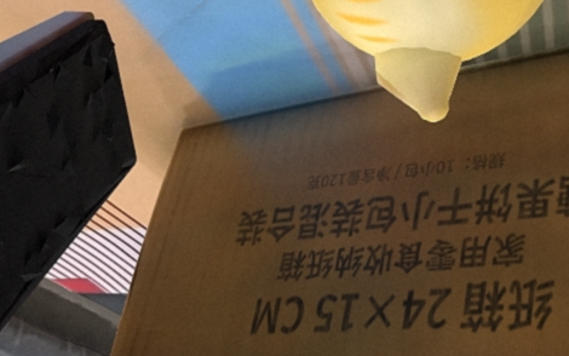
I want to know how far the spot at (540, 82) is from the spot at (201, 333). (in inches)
5.8

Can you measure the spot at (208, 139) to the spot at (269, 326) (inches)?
4.0

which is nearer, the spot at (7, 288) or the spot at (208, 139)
spot at (7, 288)

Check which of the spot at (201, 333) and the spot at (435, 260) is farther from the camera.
spot at (201, 333)

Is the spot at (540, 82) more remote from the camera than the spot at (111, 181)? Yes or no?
yes

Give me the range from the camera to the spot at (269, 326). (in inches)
8.6

